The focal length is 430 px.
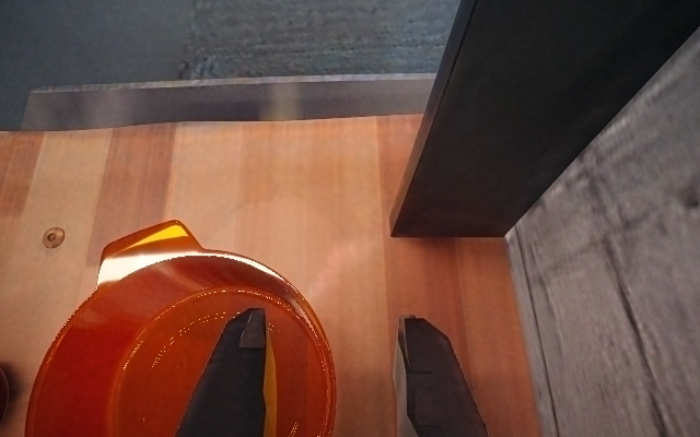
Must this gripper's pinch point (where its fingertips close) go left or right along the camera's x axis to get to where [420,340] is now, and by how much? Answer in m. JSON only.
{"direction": "right", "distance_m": 0.021}

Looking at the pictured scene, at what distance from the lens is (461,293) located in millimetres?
163

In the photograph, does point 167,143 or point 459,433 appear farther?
point 167,143

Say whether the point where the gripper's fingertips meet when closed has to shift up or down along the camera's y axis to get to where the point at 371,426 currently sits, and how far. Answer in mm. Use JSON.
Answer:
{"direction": "down", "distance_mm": 37}

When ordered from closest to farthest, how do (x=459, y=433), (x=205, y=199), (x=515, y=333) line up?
(x=459, y=433)
(x=515, y=333)
(x=205, y=199)

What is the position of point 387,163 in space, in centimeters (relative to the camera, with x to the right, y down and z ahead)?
(1.6, -2.4, 18.4)

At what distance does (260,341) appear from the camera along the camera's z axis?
0.106m

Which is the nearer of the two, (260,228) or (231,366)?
(231,366)

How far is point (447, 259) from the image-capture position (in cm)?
16.8

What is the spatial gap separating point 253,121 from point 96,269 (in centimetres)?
8.8

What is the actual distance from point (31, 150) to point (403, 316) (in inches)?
7.12

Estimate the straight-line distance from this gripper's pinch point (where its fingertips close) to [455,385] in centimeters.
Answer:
3.7

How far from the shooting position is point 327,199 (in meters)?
0.179

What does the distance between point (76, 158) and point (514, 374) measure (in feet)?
0.651

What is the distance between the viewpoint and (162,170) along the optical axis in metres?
0.185

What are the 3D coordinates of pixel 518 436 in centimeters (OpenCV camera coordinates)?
(5.7, 7.3, 14.5)

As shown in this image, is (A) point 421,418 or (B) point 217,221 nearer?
(A) point 421,418

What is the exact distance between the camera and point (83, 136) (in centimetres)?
19.3

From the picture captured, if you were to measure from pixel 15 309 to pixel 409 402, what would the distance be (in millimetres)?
156

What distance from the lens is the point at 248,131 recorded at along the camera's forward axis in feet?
0.629

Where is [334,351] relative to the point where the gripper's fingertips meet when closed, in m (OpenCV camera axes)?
(-0.002, 0.014, 0.035)

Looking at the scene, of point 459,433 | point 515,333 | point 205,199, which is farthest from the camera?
point 205,199

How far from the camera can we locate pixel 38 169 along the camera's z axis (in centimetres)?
18.7

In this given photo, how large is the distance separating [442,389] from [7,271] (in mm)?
173

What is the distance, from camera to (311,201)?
179 millimetres

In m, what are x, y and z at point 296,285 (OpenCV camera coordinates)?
(-0.020, 0.026, 0.166)

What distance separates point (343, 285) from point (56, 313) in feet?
0.359
